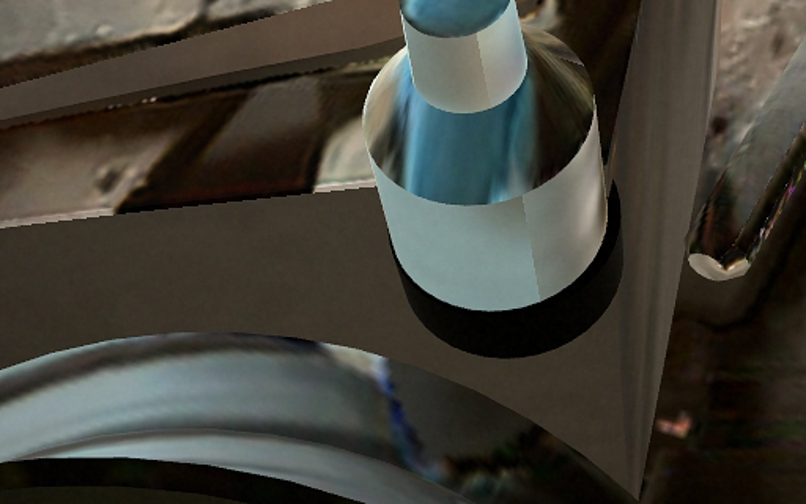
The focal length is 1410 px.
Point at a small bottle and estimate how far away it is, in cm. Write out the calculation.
Location: (507, 222)
Edges: (379, 194), (601, 148)
Apparent span = √((601 - 379)² + (194 - 148)²) = 227 px
Real span ≈ 4.9 cm
Distance = focal length · real span / apparent span = 1410 · 4.9 / 227 = 30.4 cm
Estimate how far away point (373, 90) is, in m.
0.306
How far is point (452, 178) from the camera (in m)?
0.288
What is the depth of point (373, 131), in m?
0.299
